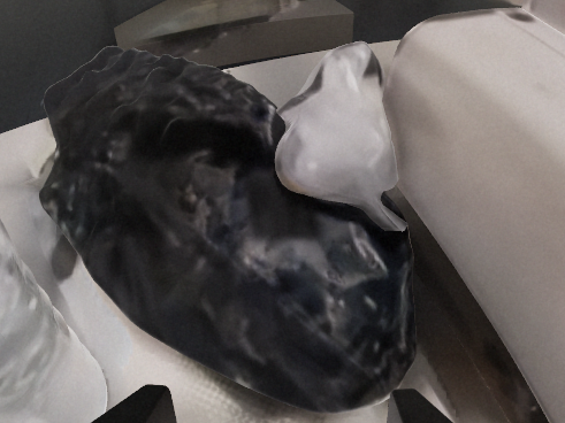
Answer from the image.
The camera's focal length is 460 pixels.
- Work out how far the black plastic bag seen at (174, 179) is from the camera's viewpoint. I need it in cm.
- roughly 21.2 cm
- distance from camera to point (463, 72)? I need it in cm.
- roughly 15.5 cm
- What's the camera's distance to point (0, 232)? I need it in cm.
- roughly 12.9 cm
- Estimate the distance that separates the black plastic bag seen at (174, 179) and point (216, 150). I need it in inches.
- roughly 1.0 in
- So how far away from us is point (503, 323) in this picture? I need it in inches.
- roughly 6.0 in
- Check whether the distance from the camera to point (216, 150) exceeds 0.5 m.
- no
